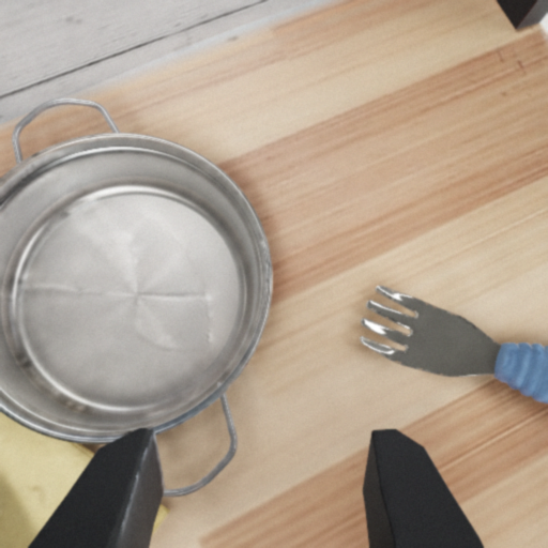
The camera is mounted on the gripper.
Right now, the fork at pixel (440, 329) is 9.5 cm from the gripper tips.
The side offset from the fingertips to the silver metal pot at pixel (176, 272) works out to 3.3 cm to the left.
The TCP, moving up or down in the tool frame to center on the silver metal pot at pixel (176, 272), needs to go 0.6 cm up.
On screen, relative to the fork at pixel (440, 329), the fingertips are lower.
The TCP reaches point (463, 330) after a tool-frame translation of 7.3 cm to the right, 1.2 cm down and 6.7 cm forward.
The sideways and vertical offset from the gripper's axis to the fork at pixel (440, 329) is 6.5 cm to the right and 1.3 cm down.
